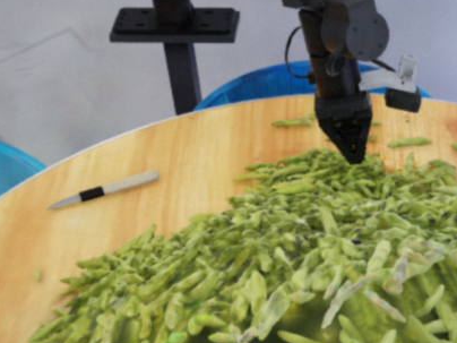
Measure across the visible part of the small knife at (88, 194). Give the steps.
True span ≈ 15.5 cm
Endpoints: (48, 207), (159, 173)
Span in pixels = √((159 − 48)² + (207 − 173)²) = 116 px
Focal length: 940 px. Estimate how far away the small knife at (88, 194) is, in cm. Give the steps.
Distance from the camera = focal length × true span ÷ span in pixels = 940 × 15.5 ÷ 116 = 125.6 cm
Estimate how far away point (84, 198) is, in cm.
128.9
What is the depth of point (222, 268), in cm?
93.7
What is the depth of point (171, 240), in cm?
113.2
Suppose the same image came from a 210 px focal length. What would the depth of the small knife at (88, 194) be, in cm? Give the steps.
Distance from the camera = focal length × true span ÷ span in pixels = 210 × 15.5 ÷ 116 = 28.1 cm
